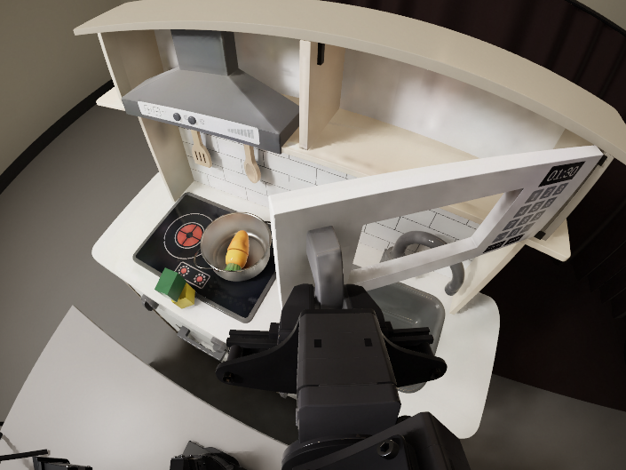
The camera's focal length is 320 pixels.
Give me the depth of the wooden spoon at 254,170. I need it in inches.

20.3 inches

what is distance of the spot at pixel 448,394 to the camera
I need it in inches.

16.9 inches

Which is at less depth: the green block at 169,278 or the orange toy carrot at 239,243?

the green block

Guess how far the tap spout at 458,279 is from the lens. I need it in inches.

16.9 inches

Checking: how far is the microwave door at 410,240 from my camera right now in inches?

8.6 inches

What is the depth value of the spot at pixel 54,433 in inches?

16.6 inches

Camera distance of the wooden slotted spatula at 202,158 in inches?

22.0 inches

